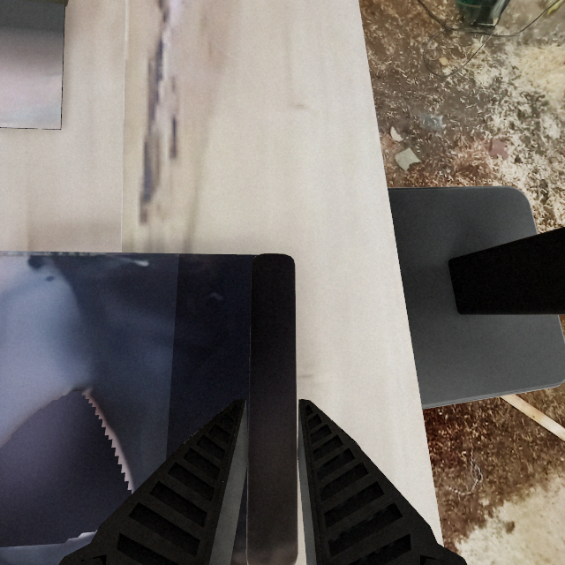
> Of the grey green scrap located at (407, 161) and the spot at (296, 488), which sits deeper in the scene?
the grey green scrap located at (407, 161)
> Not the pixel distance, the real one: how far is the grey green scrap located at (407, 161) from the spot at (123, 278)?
123.7 cm
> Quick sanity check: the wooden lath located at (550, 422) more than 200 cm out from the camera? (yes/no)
no
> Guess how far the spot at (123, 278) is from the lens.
9.6 cm
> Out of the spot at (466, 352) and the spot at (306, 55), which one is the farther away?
the spot at (466, 352)
